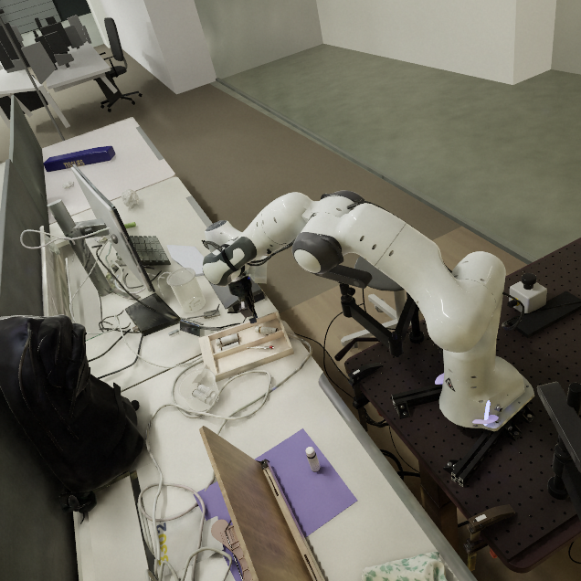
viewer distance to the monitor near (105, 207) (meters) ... 1.77
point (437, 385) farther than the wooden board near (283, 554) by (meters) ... 0.31
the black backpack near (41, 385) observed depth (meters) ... 1.19
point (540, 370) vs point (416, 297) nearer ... point (416, 297)
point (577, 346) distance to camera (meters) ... 1.37
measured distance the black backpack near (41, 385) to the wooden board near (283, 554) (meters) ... 0.66
